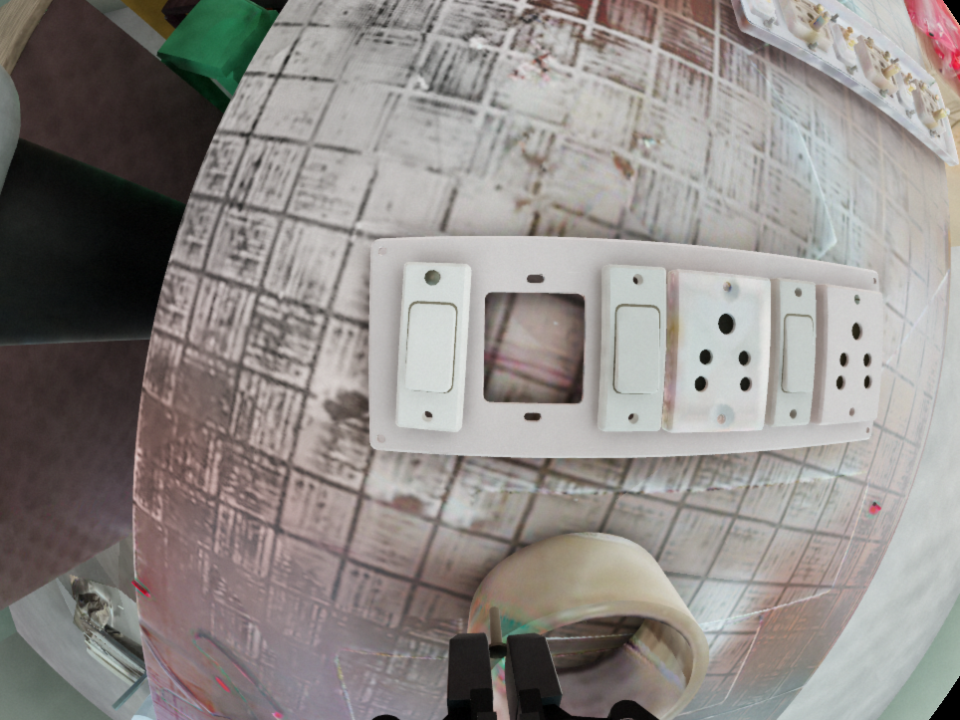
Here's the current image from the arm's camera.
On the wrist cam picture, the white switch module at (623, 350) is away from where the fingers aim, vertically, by 61 millimetres up.
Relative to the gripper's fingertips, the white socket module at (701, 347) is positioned 76 millimetres right, 62 millimetres up and 55 millimetres forward.
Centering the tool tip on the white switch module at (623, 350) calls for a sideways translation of 47 millimetres right.
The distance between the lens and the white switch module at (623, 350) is 129 millimetres.
